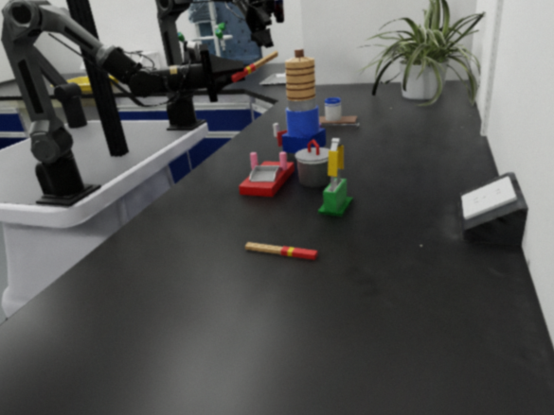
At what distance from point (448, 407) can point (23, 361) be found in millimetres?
526

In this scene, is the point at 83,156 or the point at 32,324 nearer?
the point at 32,324

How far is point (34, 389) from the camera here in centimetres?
52.6

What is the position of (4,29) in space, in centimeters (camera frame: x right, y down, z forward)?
(-56.2, -36.7, 90.1)

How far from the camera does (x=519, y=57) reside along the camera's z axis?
809 mm

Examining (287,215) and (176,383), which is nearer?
(176,383)

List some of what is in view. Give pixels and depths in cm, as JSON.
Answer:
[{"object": "grey lid", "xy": [317, 152], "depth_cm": 97.1}, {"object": "green potted plant", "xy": [427, 82], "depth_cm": 154.6}, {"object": "chopsticks", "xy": [253, 65], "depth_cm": 99.7}, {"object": "power outlet box", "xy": [495, 209], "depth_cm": 70.9}]

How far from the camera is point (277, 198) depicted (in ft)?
3.096

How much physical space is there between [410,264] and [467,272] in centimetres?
8.3

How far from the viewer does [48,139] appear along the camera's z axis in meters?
0.979

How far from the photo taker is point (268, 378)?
505mm

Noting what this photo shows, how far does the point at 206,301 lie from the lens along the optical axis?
647 millimetres

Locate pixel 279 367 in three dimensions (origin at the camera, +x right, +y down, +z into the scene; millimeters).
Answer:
(3, 192, 519)

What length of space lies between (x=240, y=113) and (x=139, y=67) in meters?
1.255

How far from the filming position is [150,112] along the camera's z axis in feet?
7.714

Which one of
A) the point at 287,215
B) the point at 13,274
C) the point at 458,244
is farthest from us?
the point at 13,274

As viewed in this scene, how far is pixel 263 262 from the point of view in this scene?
2.381 ft

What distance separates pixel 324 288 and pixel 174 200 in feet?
1.563
